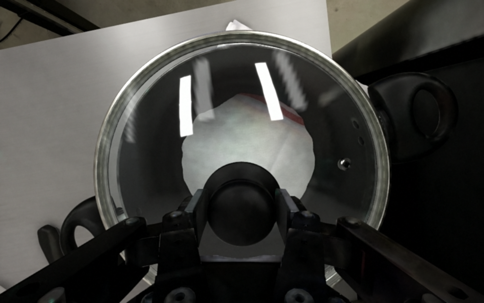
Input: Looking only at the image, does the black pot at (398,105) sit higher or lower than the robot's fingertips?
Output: higher
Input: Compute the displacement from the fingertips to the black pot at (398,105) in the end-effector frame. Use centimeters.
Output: right: 13.5 centimeters, up: 6.7 centimeters, forward: 4.6 centimeters
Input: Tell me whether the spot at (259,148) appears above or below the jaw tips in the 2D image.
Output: above
